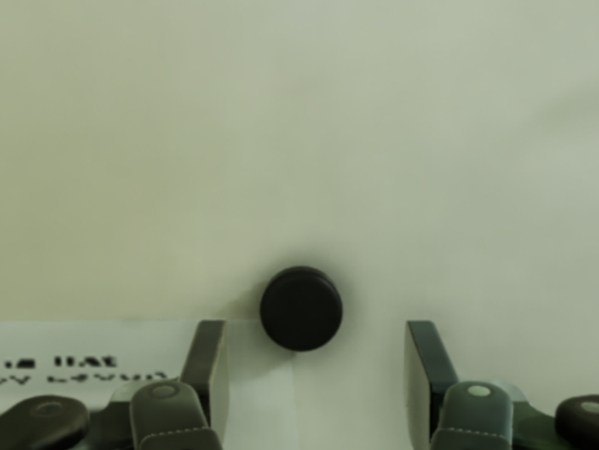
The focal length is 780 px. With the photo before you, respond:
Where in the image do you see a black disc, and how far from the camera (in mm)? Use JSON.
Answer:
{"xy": [299, 319], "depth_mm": 200}

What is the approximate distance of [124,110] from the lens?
0.20 m

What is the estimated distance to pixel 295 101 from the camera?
194 mm

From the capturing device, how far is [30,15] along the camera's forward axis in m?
0.19

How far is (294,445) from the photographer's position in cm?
21.8

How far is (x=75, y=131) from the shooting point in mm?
196

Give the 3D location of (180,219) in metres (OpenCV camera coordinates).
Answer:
(-0.031, -0.001, 0.202)

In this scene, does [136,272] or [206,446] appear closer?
[206,446]

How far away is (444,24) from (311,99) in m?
0.04

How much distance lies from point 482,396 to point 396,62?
0.290 feet

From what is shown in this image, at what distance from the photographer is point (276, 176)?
0.653 ft

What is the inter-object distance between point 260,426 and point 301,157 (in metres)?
0.07

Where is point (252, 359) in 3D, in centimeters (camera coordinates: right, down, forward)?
(-1.3, 3.6, 21.1)

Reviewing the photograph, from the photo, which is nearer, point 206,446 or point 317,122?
point 206,446

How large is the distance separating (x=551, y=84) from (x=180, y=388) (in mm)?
117

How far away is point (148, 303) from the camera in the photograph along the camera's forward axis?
20.8cm

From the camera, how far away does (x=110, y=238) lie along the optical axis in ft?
0.67
